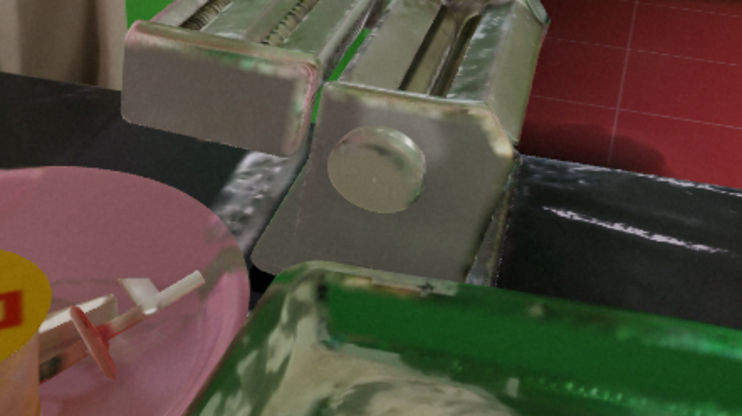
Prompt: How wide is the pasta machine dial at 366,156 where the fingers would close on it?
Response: 4.3 cm.

